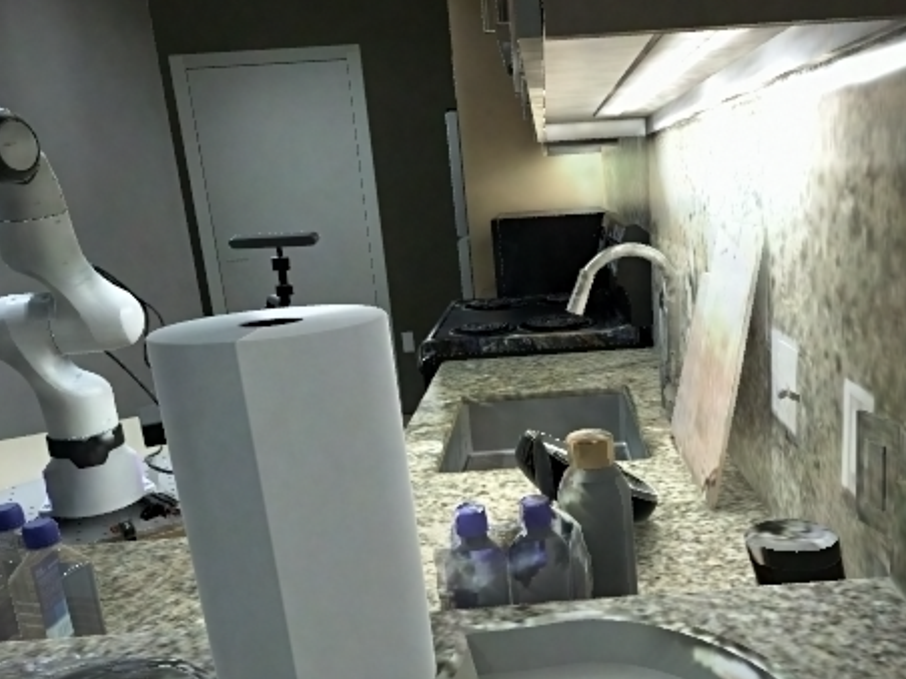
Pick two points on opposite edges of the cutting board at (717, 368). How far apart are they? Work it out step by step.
True size: about 40.1 cm
Endpoints: (697, 484), (742, 224)
Size in pixels = sqrt((742 - 697)^2 + (484 - 224)^2) = 264 px
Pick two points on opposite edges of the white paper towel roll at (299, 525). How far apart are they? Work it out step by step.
True size: about 14.8 cm
Endpoints: (188, 548), (414, 503)
Size in pixels = sqrt((414 - 188)^2 + (548 - 503)^2) = 230 px
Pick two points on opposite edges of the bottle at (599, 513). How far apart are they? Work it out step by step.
True size: about 6.1 cm
Endpoints: (569, 516), (631, 510)
Size in pixels = sqrt((631 - 569)^2 + (516 - 510)^2) = 62 px
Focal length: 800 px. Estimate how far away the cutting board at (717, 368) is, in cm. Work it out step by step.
Depth = focal length * true size / size in pixels = 800 * 40.1 / 264 = 121.5 cm
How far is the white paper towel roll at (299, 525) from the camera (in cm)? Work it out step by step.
Depth = focal length * true size / size in pixels = 800 * 14.8 / 230 = 51.5 cm
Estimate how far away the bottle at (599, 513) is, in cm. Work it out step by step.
Depth = focal length * true size / size in pixels = 800 * 6.1 / 62 = 78.7 cm
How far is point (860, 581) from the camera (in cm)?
71.3
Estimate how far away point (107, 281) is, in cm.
138.3
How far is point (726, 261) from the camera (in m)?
1.208
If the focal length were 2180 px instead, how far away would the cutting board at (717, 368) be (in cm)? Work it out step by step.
Depth = focal length * true size / size in pixels = 2180 * 40.1 / 264 = 331.1 cm
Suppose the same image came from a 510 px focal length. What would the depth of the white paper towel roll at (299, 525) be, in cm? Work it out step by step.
Depth = focal length * true size / size in pixels = 510 * 14.8 / 230 = 32.8 cm
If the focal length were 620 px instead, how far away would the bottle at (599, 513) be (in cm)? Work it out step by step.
Depth = focal length * true size / size in pixels = 620 * 6.1 / 62 = 61.0 cm
